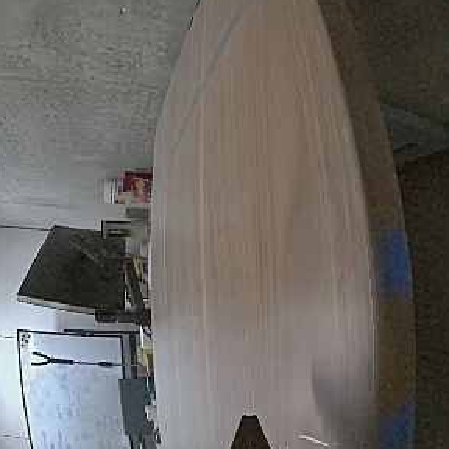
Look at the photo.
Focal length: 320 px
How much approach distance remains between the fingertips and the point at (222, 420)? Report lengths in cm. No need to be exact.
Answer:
13 cm
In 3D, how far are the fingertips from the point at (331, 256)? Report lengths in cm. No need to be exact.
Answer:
8 cm
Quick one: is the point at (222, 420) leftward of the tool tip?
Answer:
yes
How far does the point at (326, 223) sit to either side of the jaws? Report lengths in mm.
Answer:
right 32 mm
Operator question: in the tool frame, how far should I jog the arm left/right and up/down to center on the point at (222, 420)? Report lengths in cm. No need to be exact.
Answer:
left 2 cm, down 9 cm
